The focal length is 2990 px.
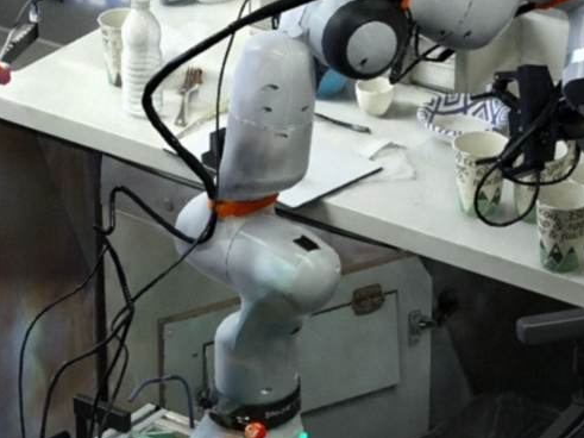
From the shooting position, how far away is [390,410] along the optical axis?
4.652m

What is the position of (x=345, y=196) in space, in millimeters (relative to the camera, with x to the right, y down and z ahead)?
(83, -34, 4630)

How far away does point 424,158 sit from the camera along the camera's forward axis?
4749 millimetres

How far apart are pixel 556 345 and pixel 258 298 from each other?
1299mm

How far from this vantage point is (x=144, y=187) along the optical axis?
4.826m

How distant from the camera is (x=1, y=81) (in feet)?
13.155

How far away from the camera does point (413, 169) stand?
4705mm

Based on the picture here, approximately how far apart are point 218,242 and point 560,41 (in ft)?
4.182

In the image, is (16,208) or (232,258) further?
(16,208)

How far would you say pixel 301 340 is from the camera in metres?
4.497

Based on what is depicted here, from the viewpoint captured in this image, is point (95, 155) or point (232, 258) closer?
point (232, 258)

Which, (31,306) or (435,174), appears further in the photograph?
(31,306)

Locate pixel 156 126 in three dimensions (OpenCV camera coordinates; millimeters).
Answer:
(-174, -118, 3835)

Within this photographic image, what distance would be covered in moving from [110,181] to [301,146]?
1.107 m

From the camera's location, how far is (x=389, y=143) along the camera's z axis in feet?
15.742

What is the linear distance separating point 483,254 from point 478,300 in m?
0.292

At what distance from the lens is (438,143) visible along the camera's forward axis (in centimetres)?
479.9
